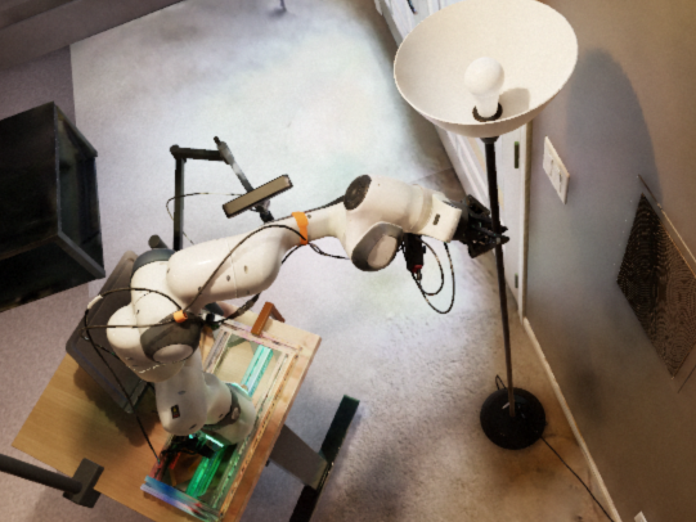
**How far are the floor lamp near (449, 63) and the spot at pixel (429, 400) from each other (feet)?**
5.5

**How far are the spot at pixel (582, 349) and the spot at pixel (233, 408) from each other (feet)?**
3.1

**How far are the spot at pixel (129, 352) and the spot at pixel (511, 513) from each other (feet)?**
5.1

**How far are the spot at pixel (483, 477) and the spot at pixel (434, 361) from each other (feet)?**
1.5

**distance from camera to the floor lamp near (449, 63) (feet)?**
3.4

